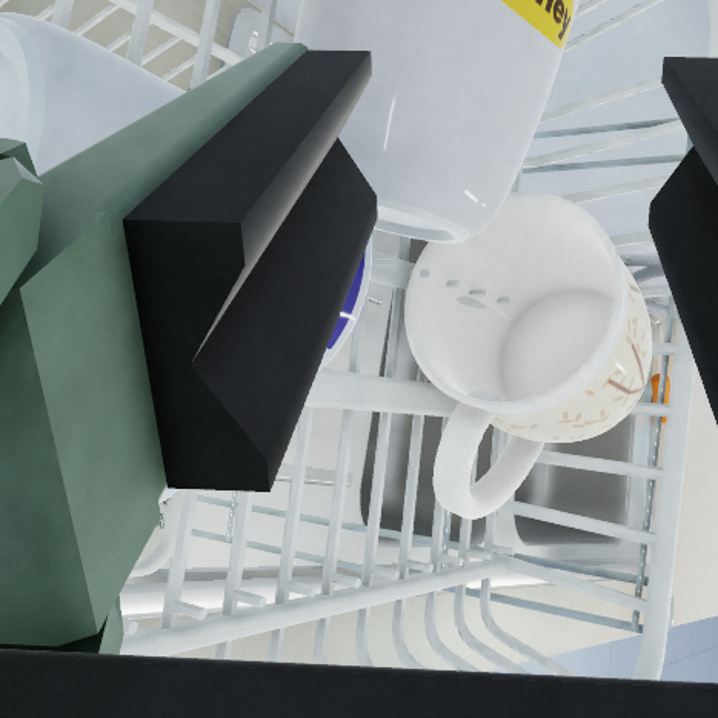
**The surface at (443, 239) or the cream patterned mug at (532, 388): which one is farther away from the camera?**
The cream patterned mug at (532, 388)

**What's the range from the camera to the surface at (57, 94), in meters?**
0.136 m

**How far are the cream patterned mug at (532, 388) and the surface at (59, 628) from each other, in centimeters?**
31.9 cm

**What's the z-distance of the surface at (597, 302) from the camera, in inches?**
14.0 in

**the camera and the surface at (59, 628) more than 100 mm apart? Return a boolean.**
False

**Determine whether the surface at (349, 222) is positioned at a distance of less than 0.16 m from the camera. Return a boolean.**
True

